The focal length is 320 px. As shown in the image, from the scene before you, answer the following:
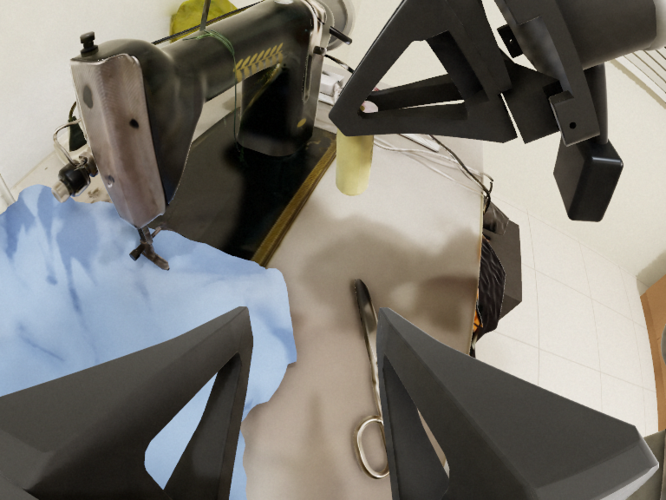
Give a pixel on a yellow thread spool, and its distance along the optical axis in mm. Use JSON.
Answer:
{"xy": [351, 154], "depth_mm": 159}

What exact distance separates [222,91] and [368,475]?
0.310 metres

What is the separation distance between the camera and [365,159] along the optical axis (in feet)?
0.534

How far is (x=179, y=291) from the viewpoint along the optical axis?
253 millimetres

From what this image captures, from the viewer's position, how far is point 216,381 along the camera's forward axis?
0.257 feet

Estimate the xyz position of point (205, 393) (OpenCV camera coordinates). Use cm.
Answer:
(-9.0, 10.1, 20.0)

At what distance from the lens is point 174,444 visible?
16.8cm

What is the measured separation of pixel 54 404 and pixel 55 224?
315 mm

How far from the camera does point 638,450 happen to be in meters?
0.018

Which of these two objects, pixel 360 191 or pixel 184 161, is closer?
pixel 360 191

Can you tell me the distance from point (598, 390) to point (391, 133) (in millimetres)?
1674

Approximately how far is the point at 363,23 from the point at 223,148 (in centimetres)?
143.3

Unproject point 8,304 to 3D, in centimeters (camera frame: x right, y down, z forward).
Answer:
(-28.8, 4.8, 18.0)

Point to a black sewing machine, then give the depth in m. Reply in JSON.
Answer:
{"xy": [268, 148], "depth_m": 0.388}

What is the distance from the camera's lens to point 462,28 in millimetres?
79

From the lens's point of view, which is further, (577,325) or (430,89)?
(577,325)

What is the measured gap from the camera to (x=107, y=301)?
229 mm

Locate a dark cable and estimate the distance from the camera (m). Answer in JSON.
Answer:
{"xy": [445, 148], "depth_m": 0.410}

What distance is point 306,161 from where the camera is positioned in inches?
15.52

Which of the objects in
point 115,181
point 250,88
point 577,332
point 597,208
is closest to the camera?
point 597,208
